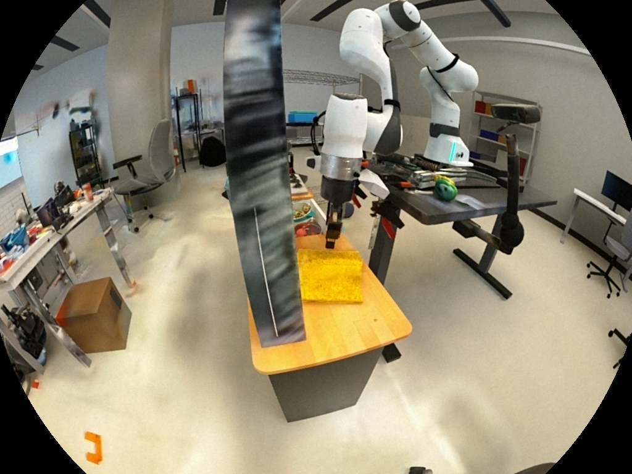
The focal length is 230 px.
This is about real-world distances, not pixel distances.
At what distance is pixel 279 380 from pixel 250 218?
1.268 ft

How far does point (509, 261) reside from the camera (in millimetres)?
1492

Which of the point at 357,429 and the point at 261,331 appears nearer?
the point at 261,331

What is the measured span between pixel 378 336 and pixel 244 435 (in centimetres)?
69.0

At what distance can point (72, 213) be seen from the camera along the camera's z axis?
635 millimetres

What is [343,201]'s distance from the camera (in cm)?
47.8

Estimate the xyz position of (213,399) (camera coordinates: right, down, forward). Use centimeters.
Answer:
(-41.2, 65.3, 68.9)

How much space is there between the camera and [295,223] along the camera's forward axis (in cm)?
87.1

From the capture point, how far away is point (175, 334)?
3.074 ft

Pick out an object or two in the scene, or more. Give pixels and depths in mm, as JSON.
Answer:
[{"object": "green egg-shaped toy", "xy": [444, 186], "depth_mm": 537}]

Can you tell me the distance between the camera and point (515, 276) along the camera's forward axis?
51.67 inches

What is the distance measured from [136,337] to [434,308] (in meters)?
1.667

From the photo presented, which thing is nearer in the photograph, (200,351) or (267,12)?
(267,12)

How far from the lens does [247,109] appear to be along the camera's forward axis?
7.05 inches

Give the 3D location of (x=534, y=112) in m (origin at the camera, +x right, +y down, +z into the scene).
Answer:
(0.334, -0.191, 0.192)

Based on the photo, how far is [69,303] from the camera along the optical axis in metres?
0.629

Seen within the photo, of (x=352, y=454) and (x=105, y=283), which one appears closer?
(x=352, y=454)

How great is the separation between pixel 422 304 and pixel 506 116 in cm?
111.4
